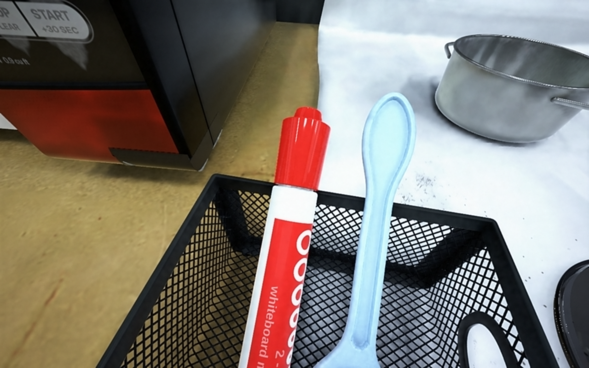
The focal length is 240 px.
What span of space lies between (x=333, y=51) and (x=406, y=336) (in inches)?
14.86

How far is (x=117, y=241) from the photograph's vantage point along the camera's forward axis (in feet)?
0.487

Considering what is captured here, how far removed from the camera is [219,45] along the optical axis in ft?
0.571

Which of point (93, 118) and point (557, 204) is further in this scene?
point (557, 204)

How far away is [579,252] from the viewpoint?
15.0cm

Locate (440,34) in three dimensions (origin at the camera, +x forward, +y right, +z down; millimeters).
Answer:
(393, 239, -245)

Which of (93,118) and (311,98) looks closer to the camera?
(93,118)

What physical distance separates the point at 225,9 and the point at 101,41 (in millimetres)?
111

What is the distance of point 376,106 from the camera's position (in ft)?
0.310

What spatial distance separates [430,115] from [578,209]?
137mm

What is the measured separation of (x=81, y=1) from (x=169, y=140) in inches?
2.51

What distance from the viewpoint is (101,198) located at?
6.70 inches

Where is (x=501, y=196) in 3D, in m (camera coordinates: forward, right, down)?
(0.180, 0.156, 0.010)

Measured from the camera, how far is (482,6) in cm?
36.4

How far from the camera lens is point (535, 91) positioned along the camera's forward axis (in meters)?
0.182

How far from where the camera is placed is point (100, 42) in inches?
3.93

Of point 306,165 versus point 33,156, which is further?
point 33,156
